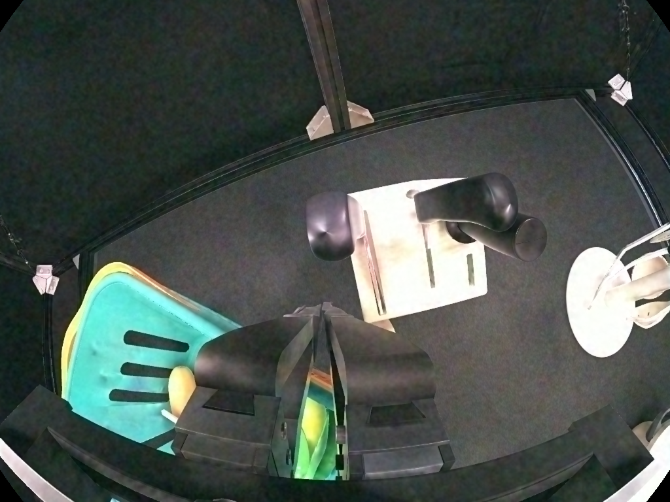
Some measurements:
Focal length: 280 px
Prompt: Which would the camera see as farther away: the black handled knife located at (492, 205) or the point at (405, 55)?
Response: The point at (405, 55)

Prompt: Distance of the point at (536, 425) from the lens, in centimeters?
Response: 18 centimetres

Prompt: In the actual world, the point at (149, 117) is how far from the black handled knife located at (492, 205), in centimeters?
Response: 29 centimetres

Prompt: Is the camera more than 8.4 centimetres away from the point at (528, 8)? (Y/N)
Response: Y

